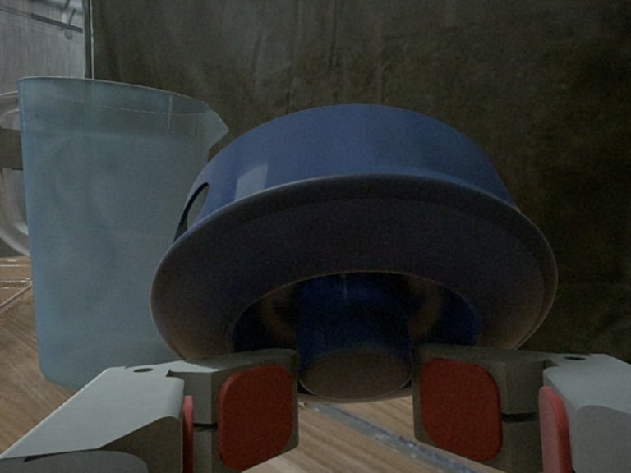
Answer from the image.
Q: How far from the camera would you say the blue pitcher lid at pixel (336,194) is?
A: Its depth is about 11.9 centimetres.
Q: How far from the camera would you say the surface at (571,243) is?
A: Its depth is about 49.7 centimetres.
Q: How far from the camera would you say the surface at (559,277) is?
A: Its depth is about 50.4 centimetres.
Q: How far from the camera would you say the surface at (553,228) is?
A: Its depth is about 50.7 centimetres.
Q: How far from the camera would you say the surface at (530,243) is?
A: Its depth is about 13.7 centimetres.
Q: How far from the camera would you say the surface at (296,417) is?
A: Its depth is about 16.0 centimetres.
